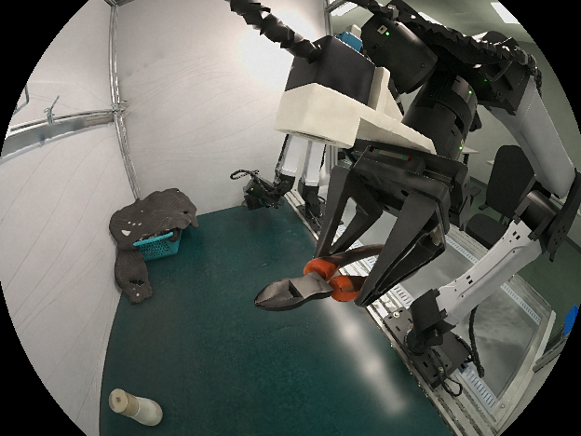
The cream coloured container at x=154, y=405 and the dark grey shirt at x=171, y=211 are 0.66 m apart.
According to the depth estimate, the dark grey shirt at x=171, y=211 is 0.71 m from the camera.
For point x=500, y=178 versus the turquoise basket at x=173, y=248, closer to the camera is the turquoise basket at x=173, y=248.
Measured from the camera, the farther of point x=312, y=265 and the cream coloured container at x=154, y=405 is the cream coloured container at x=154, y=405.
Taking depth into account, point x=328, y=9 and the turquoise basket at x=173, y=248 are 1.26 m apart.
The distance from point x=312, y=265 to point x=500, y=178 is 1.92 m.
